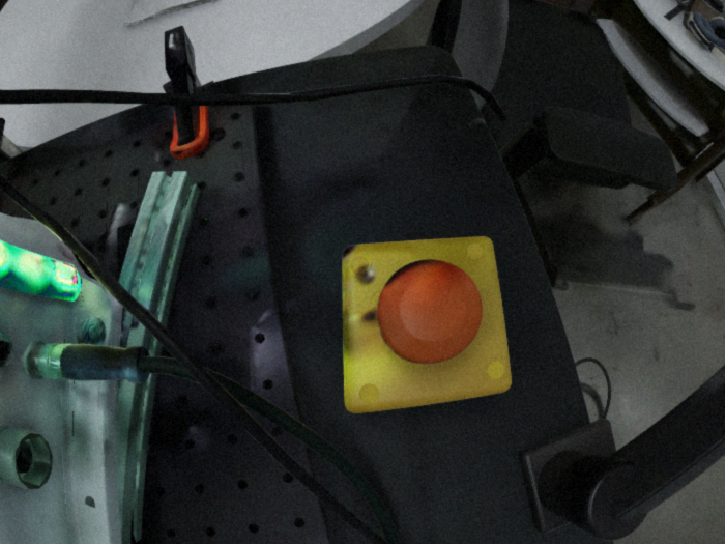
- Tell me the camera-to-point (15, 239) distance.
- About 13.9 centimetres.
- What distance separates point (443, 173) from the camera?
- About 25.8 centimetres.
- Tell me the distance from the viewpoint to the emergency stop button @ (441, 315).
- About 14.0 centimetres.
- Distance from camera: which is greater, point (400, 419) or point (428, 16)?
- Point (428, 16).
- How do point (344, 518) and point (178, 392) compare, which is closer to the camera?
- Point (344, 518).
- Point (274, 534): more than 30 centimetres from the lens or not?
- No.
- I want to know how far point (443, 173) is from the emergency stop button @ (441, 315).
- About 14.3 centimetres.
